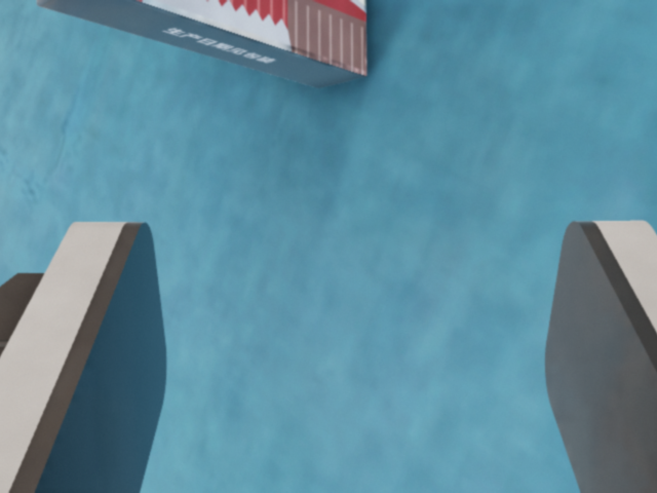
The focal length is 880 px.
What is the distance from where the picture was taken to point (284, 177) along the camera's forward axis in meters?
0.278

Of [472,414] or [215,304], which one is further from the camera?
[215,304]

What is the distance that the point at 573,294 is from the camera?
0.086 m

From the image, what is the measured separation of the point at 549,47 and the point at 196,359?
15.6cm

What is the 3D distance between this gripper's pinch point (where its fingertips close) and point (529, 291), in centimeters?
13.9

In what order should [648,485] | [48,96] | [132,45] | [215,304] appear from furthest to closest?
[48,96] → [132,45] → [215,304] → [648,485]

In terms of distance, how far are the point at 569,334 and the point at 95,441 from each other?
0.151 ft

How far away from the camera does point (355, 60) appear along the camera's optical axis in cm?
25.3

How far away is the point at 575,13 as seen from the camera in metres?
0.215

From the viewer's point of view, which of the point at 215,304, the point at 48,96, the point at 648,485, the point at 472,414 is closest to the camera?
the point at 648,485

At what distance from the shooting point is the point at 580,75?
21.3 centimetres

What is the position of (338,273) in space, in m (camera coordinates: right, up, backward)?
(0.003, -0.008, -0.261)

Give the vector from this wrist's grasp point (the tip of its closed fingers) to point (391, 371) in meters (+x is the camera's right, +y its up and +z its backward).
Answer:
(0.015, -0.027, -0.157)

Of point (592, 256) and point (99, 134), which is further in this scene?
point (99, 134)

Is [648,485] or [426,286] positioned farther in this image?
[426,286]

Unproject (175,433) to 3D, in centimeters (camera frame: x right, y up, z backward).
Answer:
(-5.3, -6.5, -30.6)

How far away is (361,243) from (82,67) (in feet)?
0.552

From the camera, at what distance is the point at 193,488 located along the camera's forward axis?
0.298 m

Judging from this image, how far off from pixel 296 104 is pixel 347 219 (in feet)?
0.142

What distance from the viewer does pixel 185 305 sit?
0.307 metres

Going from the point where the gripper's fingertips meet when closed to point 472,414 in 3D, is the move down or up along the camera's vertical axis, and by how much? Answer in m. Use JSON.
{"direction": "down", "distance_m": 0.035}

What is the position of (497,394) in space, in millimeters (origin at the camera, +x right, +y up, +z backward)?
(43, -37, -223)

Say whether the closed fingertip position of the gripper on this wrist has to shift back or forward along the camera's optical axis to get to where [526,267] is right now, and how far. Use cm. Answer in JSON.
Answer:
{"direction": "forward", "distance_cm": 13.2}

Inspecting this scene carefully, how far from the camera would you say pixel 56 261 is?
0.255 feet

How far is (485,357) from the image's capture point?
226 millimetres

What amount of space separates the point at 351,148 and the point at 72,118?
15.4cm

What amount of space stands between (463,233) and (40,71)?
9.10 inches
